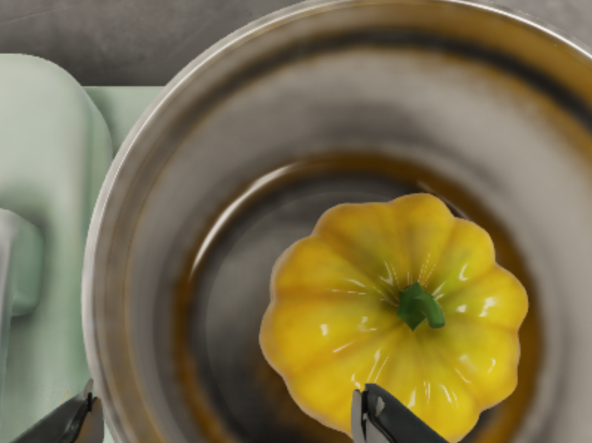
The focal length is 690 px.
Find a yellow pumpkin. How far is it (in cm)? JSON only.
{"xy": [415, 327], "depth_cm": 19.7}
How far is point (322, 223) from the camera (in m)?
0.220
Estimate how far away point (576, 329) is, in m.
0.229
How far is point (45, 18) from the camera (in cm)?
33.7
